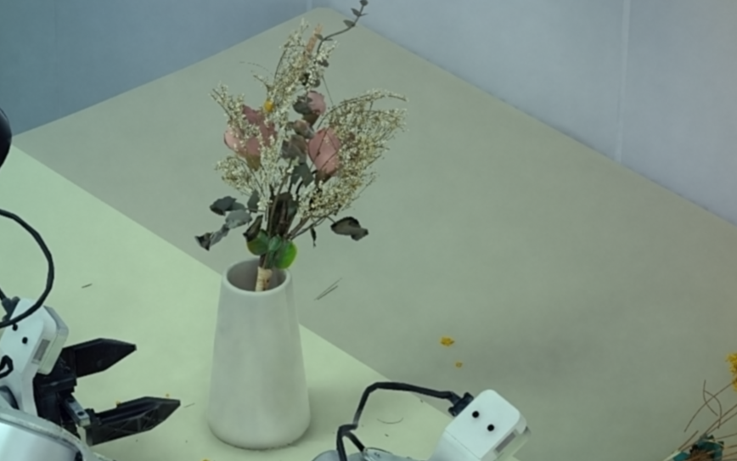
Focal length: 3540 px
Q: Depth reading at the white vase at (262, 326)? Report lengths in feet. Just the number.
A: 9
Q: From the camera's point of view, which is nearer: pixel (497, 66) or pixel (86, 62)?
A: pixel (497, 66)
Q: Depth check: which is nearer the camera, pixel (6, 171) or pixel (56, 325)?
A: pixel (56, 325)
Q: Judge whether pixel (415, 279) lies more than 20 ft away from the camera. (yes/no)
A: no
Q: Say the depth of pixel (704, 109). Report lengths in feet. Just the number.
A: 10
